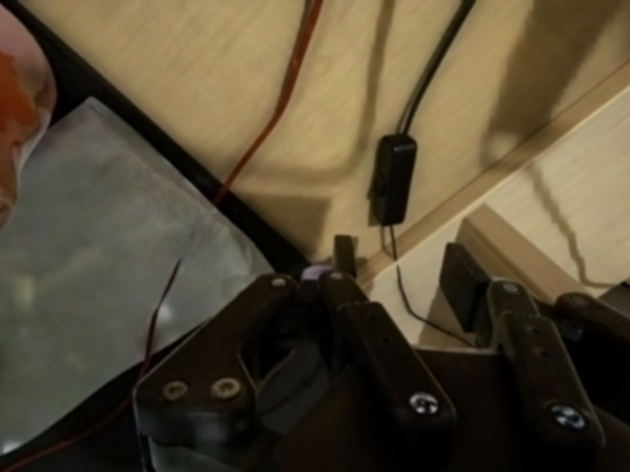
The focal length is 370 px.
how far the lamp cord switch at x=391, y=192 from point x=441, y=254 8 cm
i need the depth for point x=474, y=136 24 cm
Which one is farther, camera-wise: the red cable at x=317, y=4 or the black lamp cord at x=456, y=27? the black lamp cord
Who is nearer to the camera, point x=348, y=55 or point x=441, y=254? point x=348, y=55
